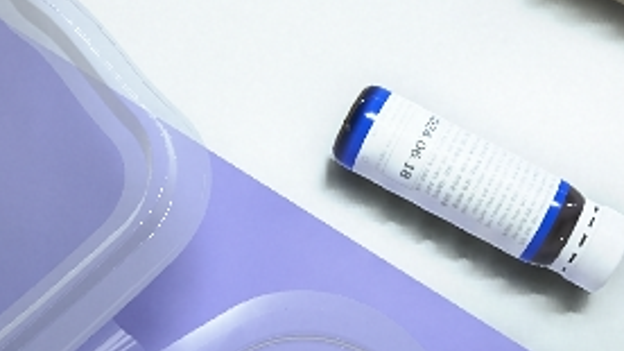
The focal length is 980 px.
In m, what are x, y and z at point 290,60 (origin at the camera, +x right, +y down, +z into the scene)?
(-0.006, -0.034, 0.288)

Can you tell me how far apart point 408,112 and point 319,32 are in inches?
1.84

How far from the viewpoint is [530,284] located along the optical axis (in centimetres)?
26.9

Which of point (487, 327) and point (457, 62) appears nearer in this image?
point (487, 327)

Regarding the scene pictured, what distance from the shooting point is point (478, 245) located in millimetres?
272

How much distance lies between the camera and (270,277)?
0.263 m

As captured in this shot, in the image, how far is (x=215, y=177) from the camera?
0.272 m

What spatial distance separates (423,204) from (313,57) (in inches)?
2.27

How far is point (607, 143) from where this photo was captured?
0.931ft

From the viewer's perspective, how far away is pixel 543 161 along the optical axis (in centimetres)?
28.1

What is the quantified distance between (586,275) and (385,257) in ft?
0.173

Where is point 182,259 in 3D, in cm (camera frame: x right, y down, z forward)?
(-3.5, 2.2, 26.4)

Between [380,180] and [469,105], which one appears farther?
[469,105]

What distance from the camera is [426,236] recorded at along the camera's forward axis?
0.272 m

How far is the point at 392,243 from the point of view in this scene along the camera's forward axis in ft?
0.888

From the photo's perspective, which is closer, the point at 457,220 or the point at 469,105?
the point at 457,220

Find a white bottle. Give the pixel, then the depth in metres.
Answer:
[399, 127], 0.256 metres
